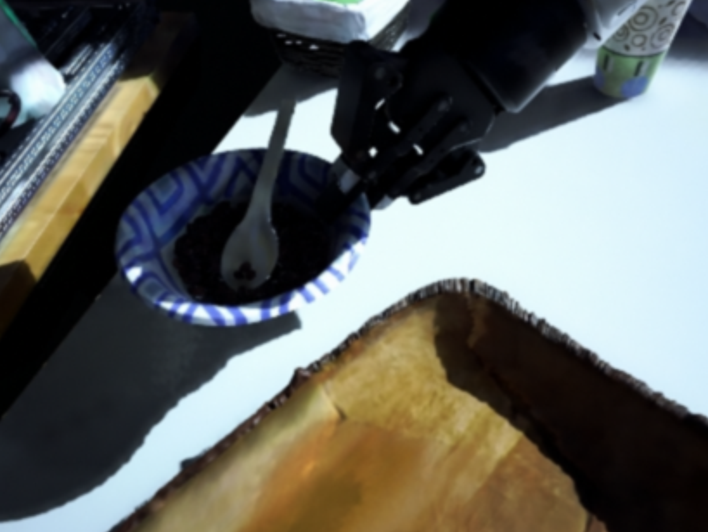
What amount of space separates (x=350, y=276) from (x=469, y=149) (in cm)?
15.2

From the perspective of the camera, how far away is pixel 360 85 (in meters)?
0.268

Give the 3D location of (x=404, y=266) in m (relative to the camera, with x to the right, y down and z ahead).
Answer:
(0.044, 0.000, 0.436)

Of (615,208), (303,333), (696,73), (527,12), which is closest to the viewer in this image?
(527,12)

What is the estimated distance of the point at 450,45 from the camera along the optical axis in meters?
0.329

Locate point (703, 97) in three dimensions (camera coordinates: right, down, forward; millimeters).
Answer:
(377, -181, 534)

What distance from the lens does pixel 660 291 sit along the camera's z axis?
0.386 m

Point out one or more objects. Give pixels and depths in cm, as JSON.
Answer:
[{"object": "spoon", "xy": [257, 241], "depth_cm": 34.2}]

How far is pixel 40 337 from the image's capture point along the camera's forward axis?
1.695ft

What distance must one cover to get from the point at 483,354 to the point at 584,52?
46.2 centimetres

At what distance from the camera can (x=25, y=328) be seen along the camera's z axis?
49.8cm

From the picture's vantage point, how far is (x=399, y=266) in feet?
1.433

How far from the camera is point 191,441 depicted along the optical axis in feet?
1.178

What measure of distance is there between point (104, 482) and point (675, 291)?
44.0 centimetres

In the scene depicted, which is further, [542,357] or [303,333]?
[303,333]

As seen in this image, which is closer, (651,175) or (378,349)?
(378,349)

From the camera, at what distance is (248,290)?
0.317 meters

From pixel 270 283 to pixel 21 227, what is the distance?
1.118ft
